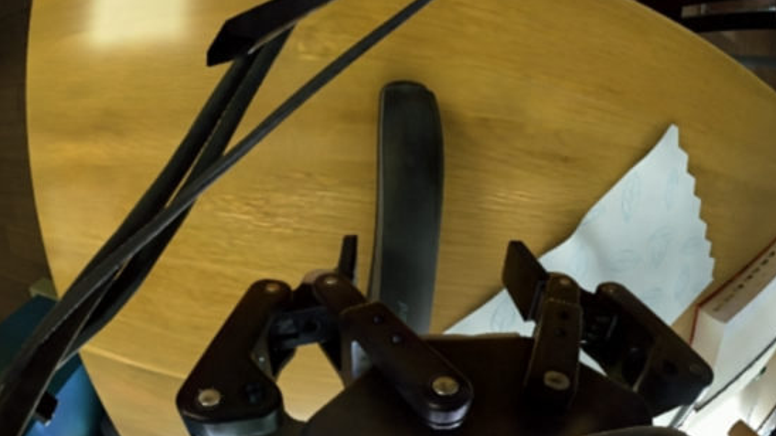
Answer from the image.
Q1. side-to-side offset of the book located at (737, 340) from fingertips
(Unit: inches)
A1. Just about 14.3 inches to the right.

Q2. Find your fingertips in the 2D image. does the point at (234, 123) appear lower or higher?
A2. The point at (234, 123) is higher in the 2D image.

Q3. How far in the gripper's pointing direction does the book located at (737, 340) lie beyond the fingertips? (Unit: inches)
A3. Looks like 0.6 inches.

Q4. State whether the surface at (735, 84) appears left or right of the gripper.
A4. Right, judging by the image.

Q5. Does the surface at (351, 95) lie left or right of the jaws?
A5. Confirmed: left.

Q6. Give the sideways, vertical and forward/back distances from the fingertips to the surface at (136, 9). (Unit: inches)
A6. The surface at (136, 9) is 7.1 inches to the left, 5.5 inches up and 1.9 inches forward.

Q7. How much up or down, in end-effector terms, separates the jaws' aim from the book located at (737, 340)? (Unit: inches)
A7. A correction of 5.1 inches down.

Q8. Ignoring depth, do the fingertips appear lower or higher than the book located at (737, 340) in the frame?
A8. In the frame, the fingertips appear higher than the book located at (737, 340).

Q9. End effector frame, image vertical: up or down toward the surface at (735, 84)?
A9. That's a move up.

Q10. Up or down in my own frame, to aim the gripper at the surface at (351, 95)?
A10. In the gripper's own frame, pointing straight at the surface at (351, 95) requires the gripper to move up.

